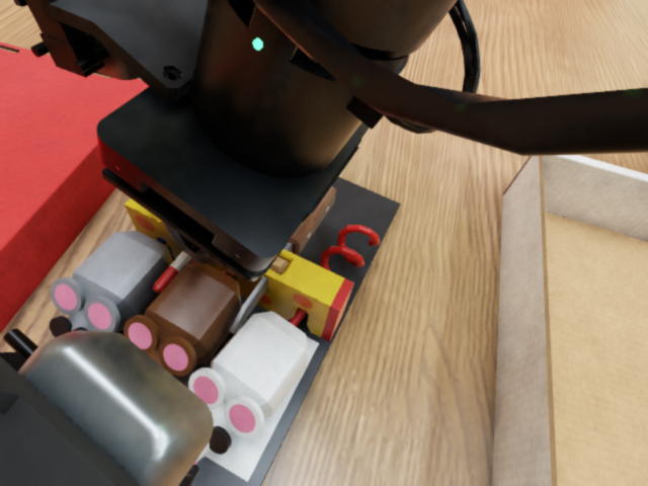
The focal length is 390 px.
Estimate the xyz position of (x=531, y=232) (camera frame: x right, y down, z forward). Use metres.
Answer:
(0.141, -0.007, 0.269)

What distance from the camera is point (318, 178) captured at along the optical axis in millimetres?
141

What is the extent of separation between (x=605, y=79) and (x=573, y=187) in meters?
0.278

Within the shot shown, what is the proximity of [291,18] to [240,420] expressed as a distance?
17.8 cm

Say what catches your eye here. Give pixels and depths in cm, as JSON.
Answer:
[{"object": "white mouse", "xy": [254, 395], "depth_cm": 19.2}, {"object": "cane", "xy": [170, 269], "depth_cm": 22.5}]

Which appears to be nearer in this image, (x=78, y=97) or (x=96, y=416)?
(x=96, y=416)

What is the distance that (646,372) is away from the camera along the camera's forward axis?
0.877 ft

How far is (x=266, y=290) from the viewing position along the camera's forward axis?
236 millimetres

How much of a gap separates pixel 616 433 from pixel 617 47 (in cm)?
53.8

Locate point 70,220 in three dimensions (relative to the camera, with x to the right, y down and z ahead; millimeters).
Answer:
(-172, -15, 268)

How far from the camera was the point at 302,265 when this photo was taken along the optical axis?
0.743 feet

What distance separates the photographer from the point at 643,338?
0.282m

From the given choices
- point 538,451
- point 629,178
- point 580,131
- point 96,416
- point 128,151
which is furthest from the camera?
point 629,178

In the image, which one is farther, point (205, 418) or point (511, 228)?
point (511, 228)

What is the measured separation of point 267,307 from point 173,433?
17.3 cm

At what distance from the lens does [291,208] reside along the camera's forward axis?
131 mm

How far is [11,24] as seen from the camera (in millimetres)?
413

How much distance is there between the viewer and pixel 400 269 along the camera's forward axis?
0.295 m
